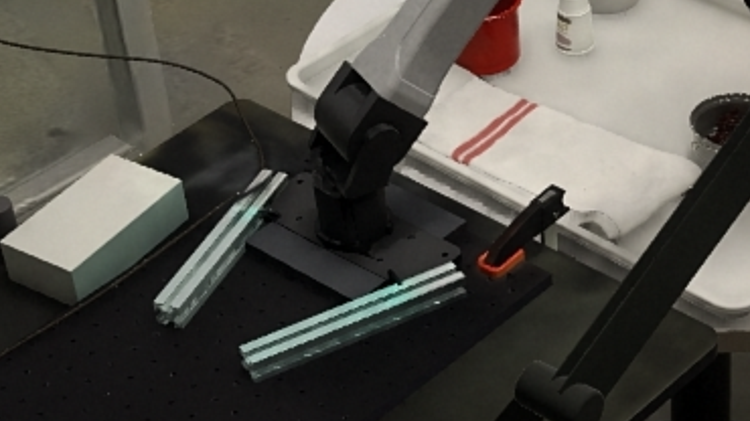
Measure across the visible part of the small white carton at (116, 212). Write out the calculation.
True span ~ 16.3 cm
Edges: (25, 285), (166, 174)
Span in pixels = sqrt((166 - 25)**2 + (285 - 174)**2) = 179 px
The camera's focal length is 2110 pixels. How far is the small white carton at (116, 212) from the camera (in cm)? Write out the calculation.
Distance = focal length * true span / span in pixels = 2110 * 16.3 / 179 = 192.1 cm
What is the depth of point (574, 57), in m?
2.354
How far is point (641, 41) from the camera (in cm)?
237.1
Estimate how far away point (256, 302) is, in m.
1.824
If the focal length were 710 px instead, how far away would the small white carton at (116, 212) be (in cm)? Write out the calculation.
Distance = focal length * true span / span in pixels = 710 * 16.3 / 179 = 64.7 cm
